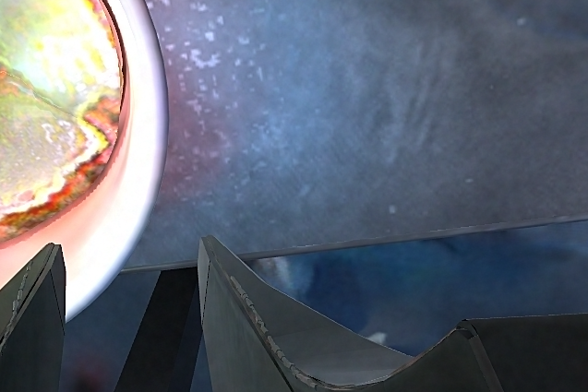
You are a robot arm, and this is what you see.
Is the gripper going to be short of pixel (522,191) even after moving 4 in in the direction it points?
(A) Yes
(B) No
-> (B) No
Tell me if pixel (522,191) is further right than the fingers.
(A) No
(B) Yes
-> (B) Yes
